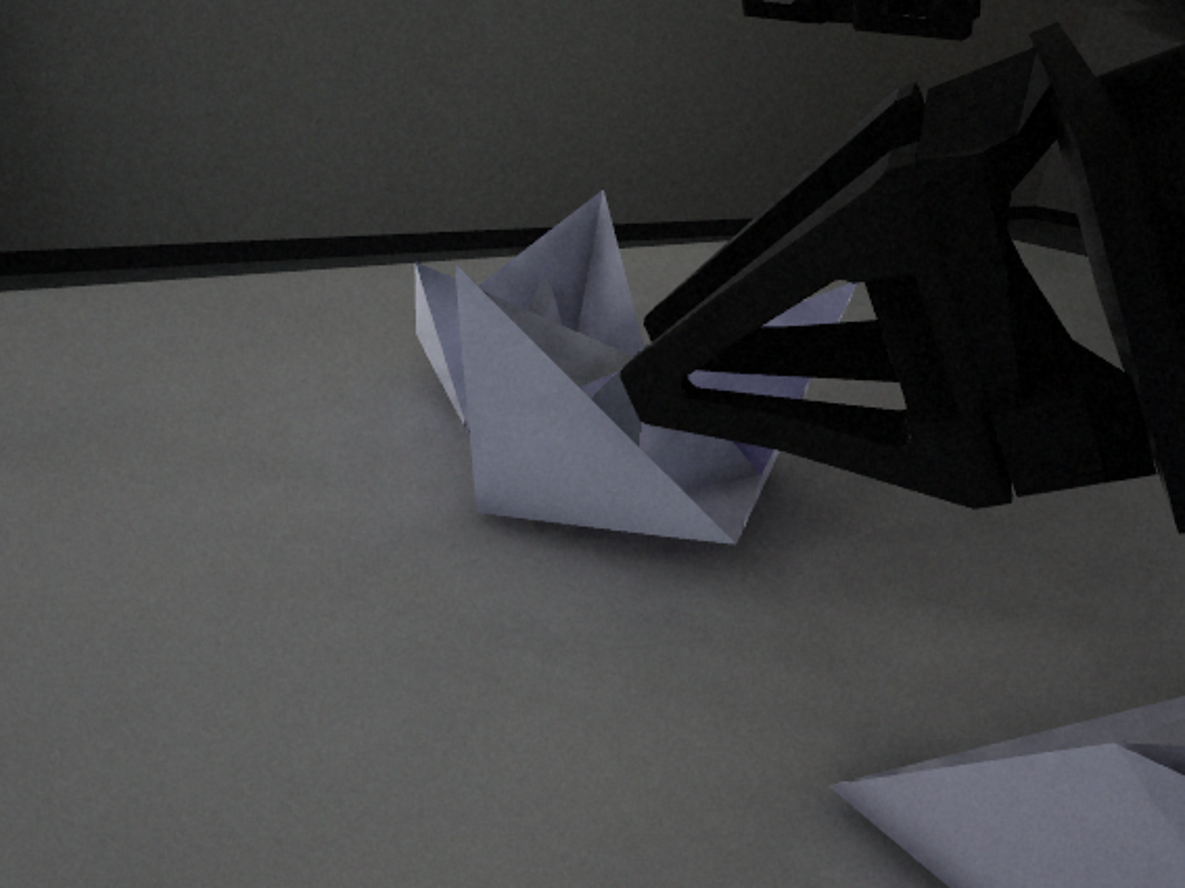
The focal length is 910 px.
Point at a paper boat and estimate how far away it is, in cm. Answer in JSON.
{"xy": [533, 475], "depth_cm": 26.6}
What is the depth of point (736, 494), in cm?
29.8
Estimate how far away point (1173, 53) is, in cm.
15.4
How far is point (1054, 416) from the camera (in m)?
0.155
